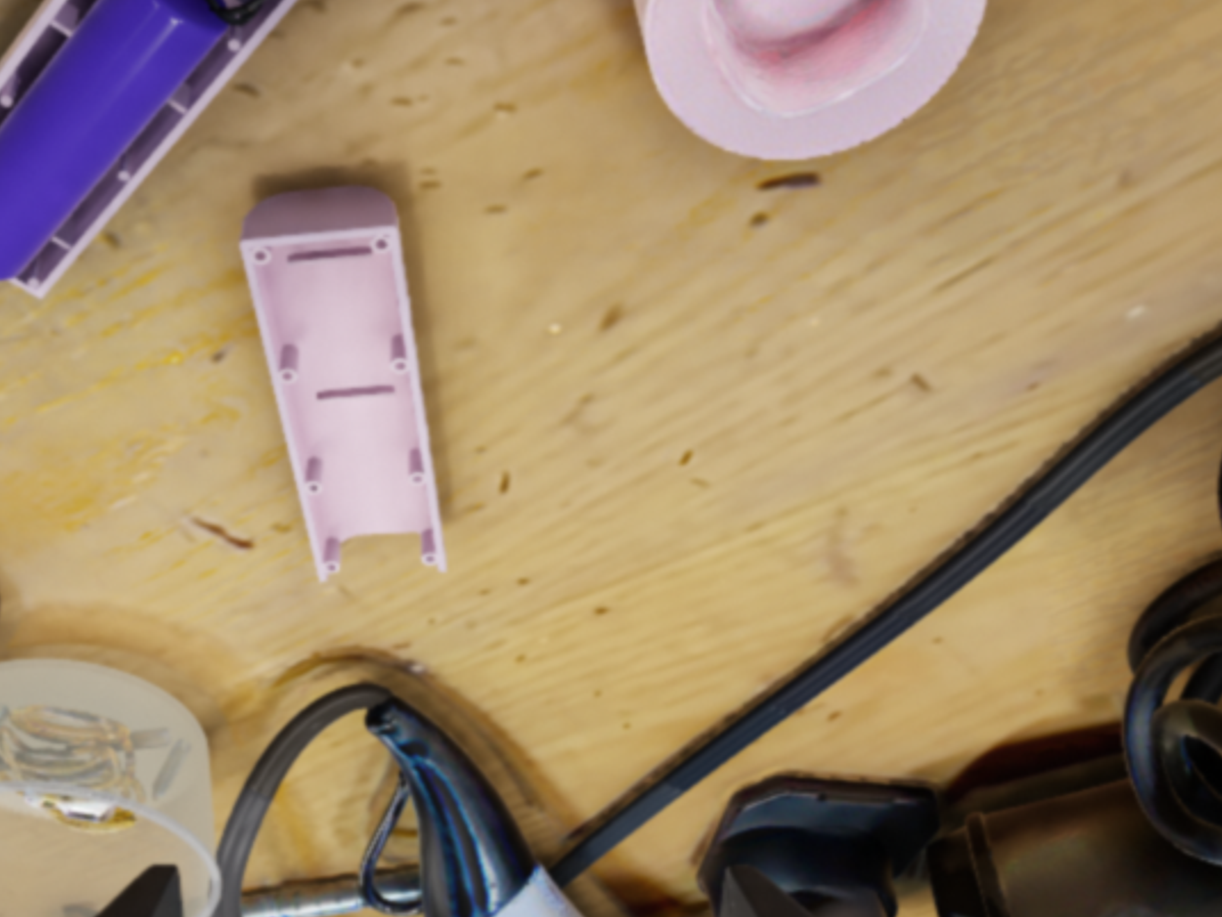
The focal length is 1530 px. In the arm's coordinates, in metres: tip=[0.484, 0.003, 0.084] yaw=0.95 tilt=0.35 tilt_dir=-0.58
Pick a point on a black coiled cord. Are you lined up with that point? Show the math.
Black coiled cord: pixel (1172, 788)
Where the gripper would land: (429, 243)
Offset right in the picture: about 0.143 m
Offset up in the picture: about -0.109 m
Picture right, in the arm's axes = (cos(yaw), sin(yaw)) = (cos(0.95), sin(0.95)) = (0.582, 0.813)
Picture up, in the arm's axes = (-sin(yaw), cos(yaw)) = (-0.813, 0.582)
Move = offset right * picture right + offset up * picture up = 0.143 * (0.582, 0.813) + (-0.109) * (-0.813, 0.582) = (0.172, 0.053) m
New position = tip + move = (0.484, 0.003) + (0.172, 0.053) = (0.656, 0.056) m
Distance to move = sqrt(0.172^2 + 0.053^2) = 0.180 m
Lined up (within 0.02 m)? 0.180 >= 0.02, so no
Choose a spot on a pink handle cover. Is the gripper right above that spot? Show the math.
Pink handle cover: pixel (386, 475)
Where the gripper would land: (429, 243)
Offset right in the picture: about -0.008 m
Offset up in the picture: about -0.049 m
Picture right, in the arm's axes = (cos(yaw), sin(yaw)) = (cos(0.95), sin(0.95)) = (0.582, 0.813)
Picture up, in the arm's axes = (-sin(yaw), cos(yaw)) = (-0.813, 0.582)
Move = offset right * picture right + offset up * picture up = -0.008 * (0.582, 0.813) + (-0.049) * (-0.813, 0.582) = (0.035, -0.035) m
New position = tip + move = (0.484, 0.003) + (0.035, -0.035) = (0.519, -0.032) m
Distance to move = sqrt(0.035^2 + (-0.035)^2) = 0.049 m
Lined up (within 0.02 m)? 0.049 >= 0.02, so no
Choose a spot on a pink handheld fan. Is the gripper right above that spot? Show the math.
Pink handheld fan: pixel (160, 60)
Where the gripper would land: (429, 243)
Offset right in the picture: about -0.033 m
Offset up in the picture: about 0.045 m
Picture right, in the arm's axes = (cos(yaw), sin(yaw)) = (cos(0.95), sin(0.95)) = (0.582, 0.813)
Picture up, in the arm's axes = (-sin(yaw), cos(yaw)) = (-0.813, 0.582)
Move = offset right * picture right + offset up * picture up = -0.033 * (0.582, 0.813) + 0.045 * (-0.813, 0.582) = (-0.056, -0.001) m
New position = tip + move = (0.484, 0.003) + (-0.056, -0.001) = (0.428, 0.002) m
Distance to move = sqrt((-0.056)^2 + (-0.001)^2) = 0.056 m
Lined up (within 0.02 m)? 0.056 >= 0.02, so no
